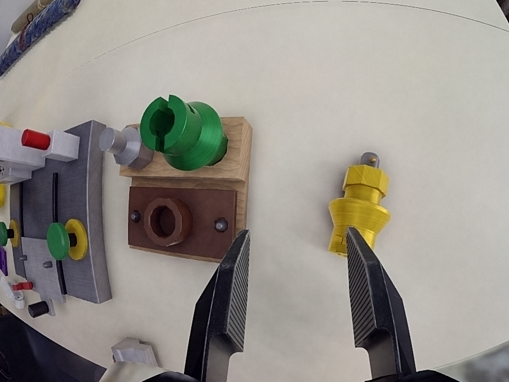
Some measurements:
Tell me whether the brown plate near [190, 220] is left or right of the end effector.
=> left
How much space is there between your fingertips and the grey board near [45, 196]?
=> 306 millimeters
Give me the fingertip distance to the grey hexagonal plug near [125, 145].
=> 134 millimeters
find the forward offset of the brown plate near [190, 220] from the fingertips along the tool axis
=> 44 millimeters
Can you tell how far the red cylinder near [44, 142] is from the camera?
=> 145 millimeters
